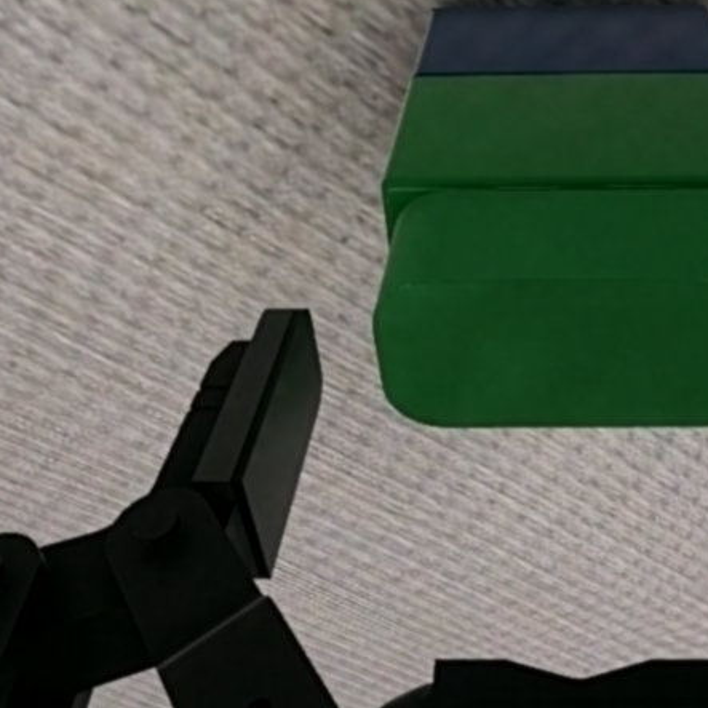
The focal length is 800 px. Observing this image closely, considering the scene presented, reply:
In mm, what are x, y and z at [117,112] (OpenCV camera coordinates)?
(-58, -61, 207)

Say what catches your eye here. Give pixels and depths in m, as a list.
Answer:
- green block (654, 288): 0.097 m
- dark blue box (608, 35): 0.148 m

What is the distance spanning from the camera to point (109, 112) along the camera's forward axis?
0.21 m

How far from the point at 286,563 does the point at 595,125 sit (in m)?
0.25

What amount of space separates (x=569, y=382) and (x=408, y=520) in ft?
0.67

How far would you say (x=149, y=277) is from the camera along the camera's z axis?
0.24 metres

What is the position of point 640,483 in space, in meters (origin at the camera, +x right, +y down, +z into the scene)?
(0.100, 0.045, 0.275)

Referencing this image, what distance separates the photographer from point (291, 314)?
0.451 feet

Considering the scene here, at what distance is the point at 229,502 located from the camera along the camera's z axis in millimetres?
117

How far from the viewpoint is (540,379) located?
0.11 m

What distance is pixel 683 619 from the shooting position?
1.082ft

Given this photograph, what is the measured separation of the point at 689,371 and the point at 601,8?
0.311 ft

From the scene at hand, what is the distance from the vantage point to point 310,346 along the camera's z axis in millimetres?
144

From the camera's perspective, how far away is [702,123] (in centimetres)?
11.8
